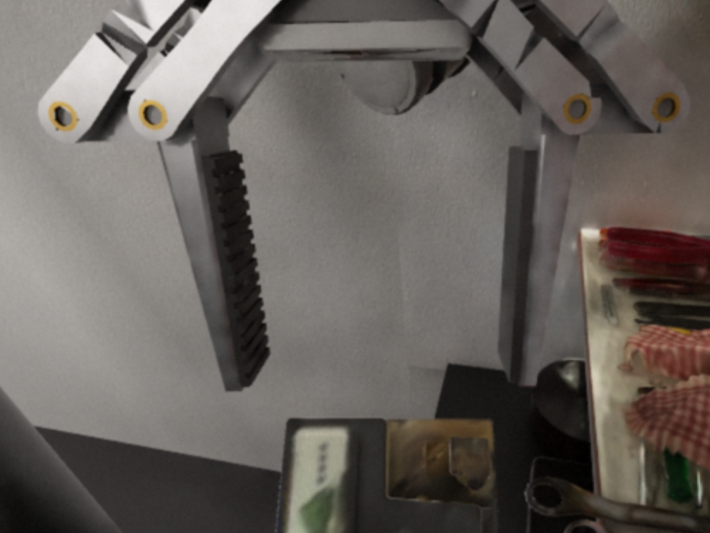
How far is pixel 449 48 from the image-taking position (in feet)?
0.352

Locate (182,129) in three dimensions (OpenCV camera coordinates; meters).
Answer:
(-0.038, -0.030, 0.117)

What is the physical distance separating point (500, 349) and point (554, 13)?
0.289 feet

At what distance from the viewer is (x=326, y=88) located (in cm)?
76.8

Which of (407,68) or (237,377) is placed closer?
(237,377)

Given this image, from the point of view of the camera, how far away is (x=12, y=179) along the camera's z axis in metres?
1.102

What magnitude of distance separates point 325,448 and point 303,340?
961 millimetres

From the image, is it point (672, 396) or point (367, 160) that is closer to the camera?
point (672, 396)

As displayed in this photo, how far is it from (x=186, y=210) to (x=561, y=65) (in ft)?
0.301

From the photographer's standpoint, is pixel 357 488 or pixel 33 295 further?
pixel 33 295

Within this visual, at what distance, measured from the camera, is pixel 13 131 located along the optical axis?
1.026 m

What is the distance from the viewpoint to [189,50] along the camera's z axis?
10.9cm

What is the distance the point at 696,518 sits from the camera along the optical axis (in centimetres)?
32.9

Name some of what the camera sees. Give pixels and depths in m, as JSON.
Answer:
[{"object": "long ring spanner", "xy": [577, 496], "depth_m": 0.355}]

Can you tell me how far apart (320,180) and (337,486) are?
74.7cm

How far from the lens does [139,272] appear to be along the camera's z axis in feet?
3.750

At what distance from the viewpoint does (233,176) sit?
13.2 centimetres

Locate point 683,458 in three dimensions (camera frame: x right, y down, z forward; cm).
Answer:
(28.3, 16.5, 36.5)
